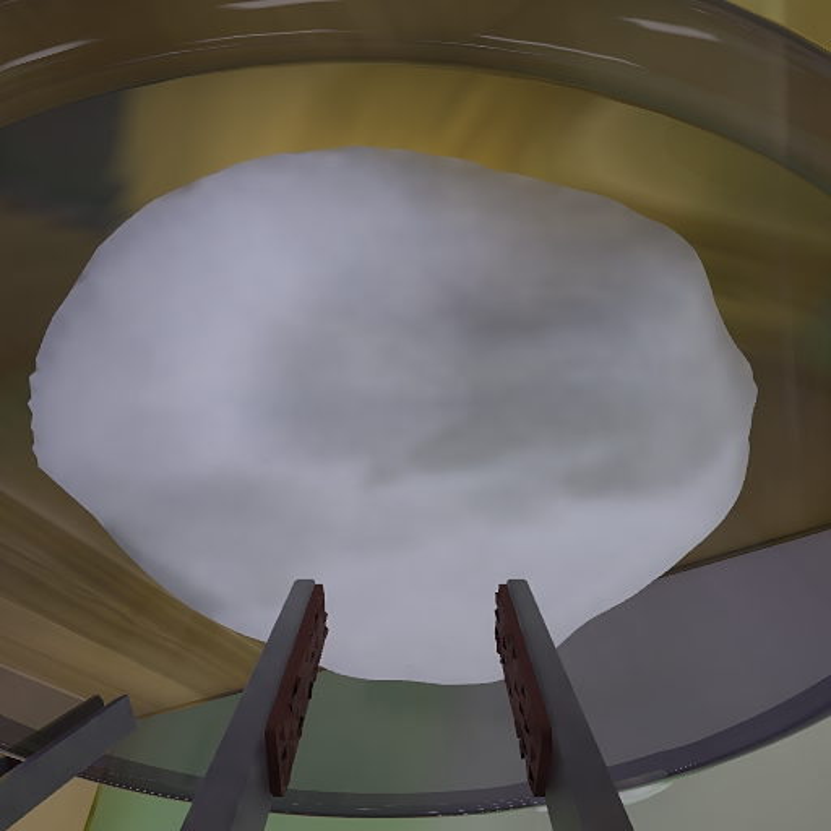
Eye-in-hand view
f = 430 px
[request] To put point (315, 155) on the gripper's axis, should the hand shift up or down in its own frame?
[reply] Up.
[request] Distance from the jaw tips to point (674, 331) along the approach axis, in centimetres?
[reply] 0.6 centimetres.
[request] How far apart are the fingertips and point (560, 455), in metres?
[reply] 0.061 metres.
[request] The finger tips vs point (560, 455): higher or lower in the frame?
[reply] Lower.
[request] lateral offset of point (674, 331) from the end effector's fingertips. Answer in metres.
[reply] Right: 0.062 metres.
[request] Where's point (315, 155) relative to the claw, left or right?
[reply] Left.
